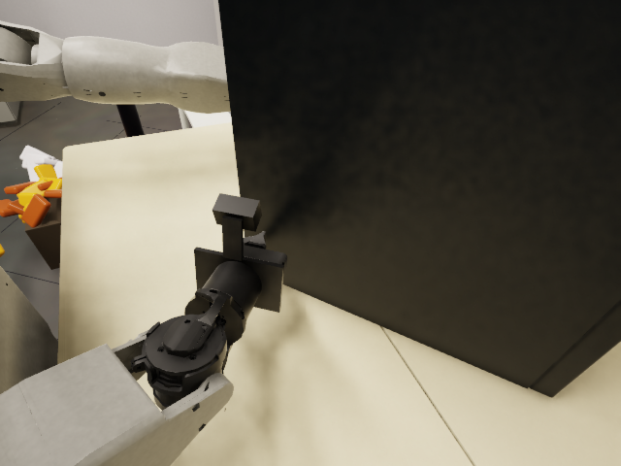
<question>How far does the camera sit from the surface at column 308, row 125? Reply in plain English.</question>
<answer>The camera is 37.4 cm from the surface at column 308, row 125.</answer>
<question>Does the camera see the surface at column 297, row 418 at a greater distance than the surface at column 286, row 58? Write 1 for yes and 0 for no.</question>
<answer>1</answer>
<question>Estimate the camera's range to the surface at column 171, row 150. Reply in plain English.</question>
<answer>Maybe 81.8 cm.</answer>
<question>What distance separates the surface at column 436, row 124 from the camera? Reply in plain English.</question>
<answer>It's about 31.6 cm away.</answer>
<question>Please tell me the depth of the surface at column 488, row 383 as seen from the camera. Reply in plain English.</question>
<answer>It's roughly 47.6 cm from the lens.</answer>
